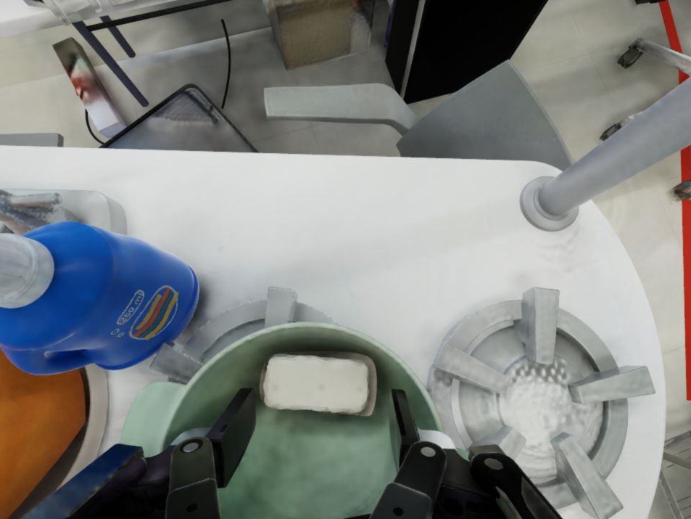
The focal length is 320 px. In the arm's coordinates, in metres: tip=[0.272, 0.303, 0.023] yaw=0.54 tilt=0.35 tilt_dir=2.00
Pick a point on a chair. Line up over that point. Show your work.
Chair: at (491, 117)
Going straight down, the gripper lands at: (324, 399)
Error right in the image ~ 0.202 m
Error up in the image ~ 0.312 m
Image right, in the arm's axes = (cos(yaw), sin(yaw)) = (cos(0.54), sin(0.54)) = (0.858, 0.514)
Image up, in the arm's axes = (-sin(yaw), cos(yaw)) = (-0.514, 0.858)
Move = error right * image right + error up * image up = 0.202 * (0.858, 0.514) + 0.312 * (-0.514, 0.858) = (0.013, 0.372) m
New position = tip + move = (0.272, 0.303) + (0.013, 0.372) = (0.285, 0.675) m
Length of the move = sqrt(0.013**2 + 0.372**2) = 0.372 m
Already lined up (within 0.02 m)? 0.372 >= 0.02, so no
